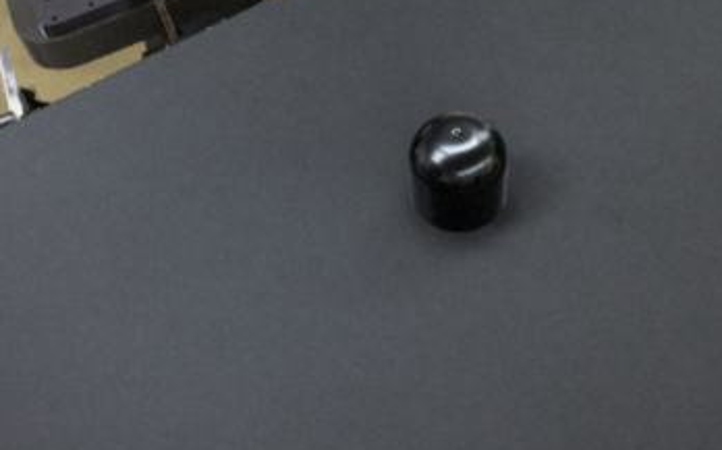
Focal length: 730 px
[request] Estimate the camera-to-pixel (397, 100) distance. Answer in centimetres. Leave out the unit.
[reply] 46.5
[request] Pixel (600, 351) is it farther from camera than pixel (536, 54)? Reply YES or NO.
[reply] NO
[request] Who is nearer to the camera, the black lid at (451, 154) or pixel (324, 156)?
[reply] black lid at (451, 154)
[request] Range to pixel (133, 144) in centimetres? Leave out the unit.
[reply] 46.8
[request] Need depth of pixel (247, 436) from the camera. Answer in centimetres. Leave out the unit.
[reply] 35.3
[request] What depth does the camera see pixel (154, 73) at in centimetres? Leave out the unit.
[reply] 50.5
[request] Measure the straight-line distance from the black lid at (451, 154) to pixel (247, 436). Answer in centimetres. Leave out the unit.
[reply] 16.9
